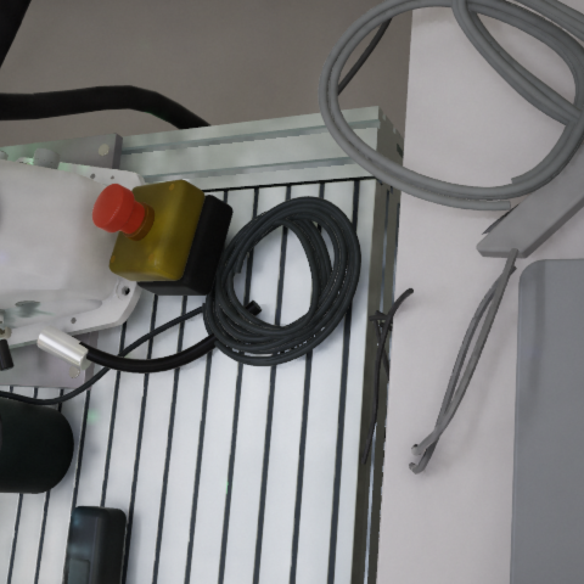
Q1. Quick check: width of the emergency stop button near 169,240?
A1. 10.8 centimetres

